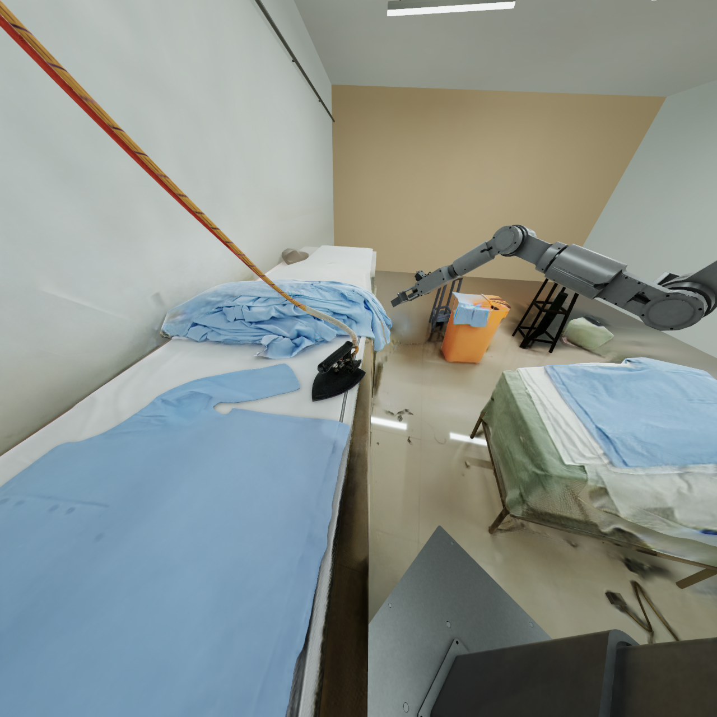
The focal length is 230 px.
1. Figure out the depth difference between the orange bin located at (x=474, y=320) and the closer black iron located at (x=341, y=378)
125.6 centimetres.
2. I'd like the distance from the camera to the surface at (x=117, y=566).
36.3 centimetres.
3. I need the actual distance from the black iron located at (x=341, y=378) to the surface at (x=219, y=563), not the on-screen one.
47.7 centimetres.
